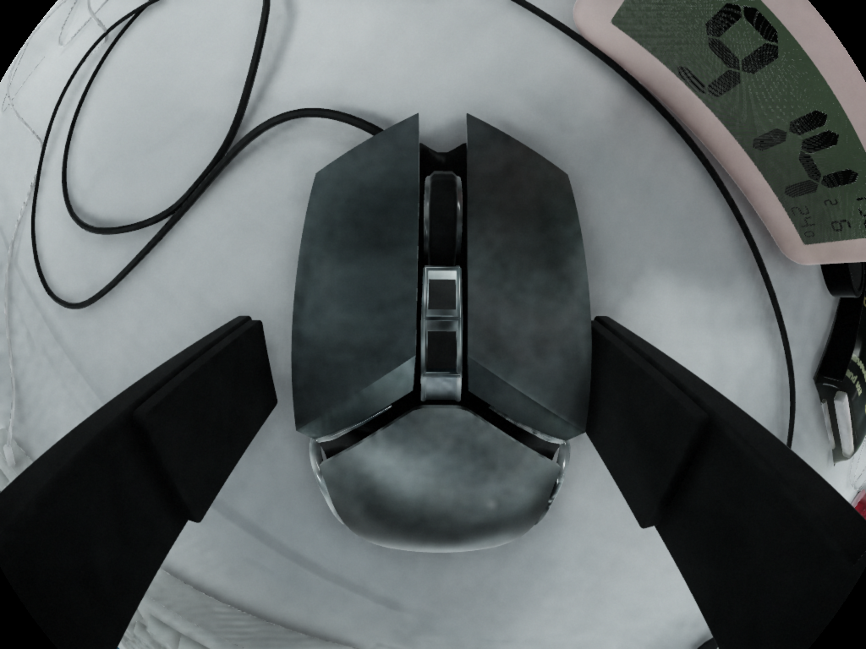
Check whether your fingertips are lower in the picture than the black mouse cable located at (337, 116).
yes

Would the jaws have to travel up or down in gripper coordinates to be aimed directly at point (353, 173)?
up

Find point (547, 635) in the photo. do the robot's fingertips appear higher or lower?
higher

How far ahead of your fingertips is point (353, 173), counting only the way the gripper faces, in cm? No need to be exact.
1cm

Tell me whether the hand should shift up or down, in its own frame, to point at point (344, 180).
up

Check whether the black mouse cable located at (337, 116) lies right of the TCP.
no

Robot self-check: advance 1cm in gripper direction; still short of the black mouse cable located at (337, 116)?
yes

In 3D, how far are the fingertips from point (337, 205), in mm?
40mm

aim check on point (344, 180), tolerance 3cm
no

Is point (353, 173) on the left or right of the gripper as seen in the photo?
left

